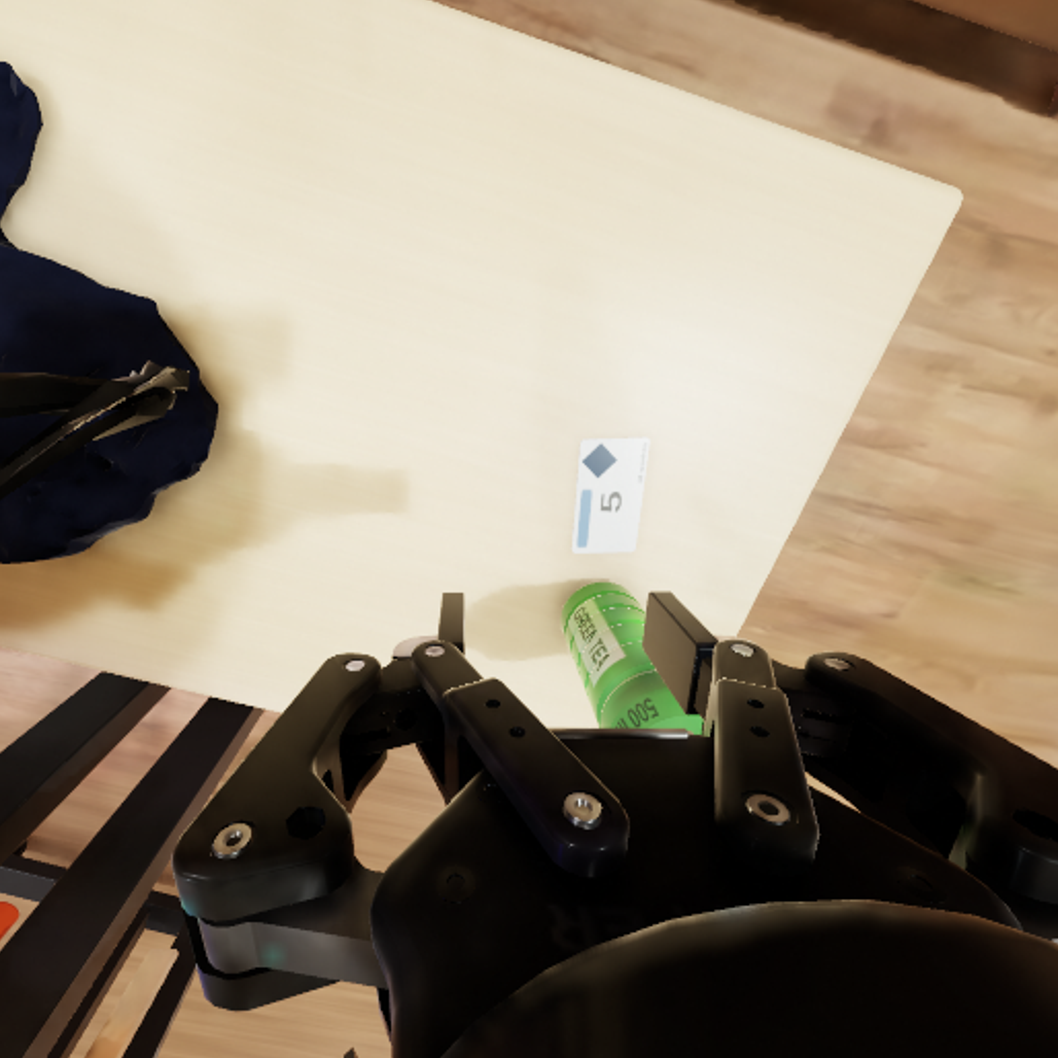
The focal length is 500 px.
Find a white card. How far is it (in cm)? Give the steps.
Location: (616, 466)
Edges: (605, 551), (615, 438)
Span in the image = √((615 - 605)² + (551 - 438)²) = 113 px
True span ≈ 8.4 cm
Distance from the camera = focal length · true span / span in the image = 500 · 8.4 / 113 = 37.2 cm
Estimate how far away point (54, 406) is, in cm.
8.4
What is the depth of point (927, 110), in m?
0.645
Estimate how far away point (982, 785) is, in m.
0.079
